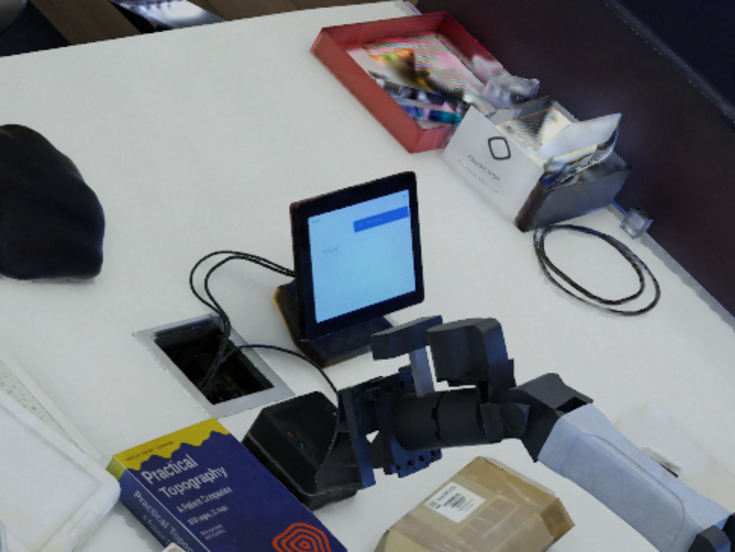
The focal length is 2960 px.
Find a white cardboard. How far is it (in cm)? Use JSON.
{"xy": [496, 164], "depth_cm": 434.3}
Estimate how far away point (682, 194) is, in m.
4.484
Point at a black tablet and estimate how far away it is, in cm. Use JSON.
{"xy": [334, 232], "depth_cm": 379.2}
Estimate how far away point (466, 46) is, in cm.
465.4
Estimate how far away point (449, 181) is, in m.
4.359
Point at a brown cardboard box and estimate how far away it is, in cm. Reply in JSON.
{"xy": [423, 549], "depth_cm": 352.4}
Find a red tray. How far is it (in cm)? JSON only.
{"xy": [376, 31], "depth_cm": 455.3}
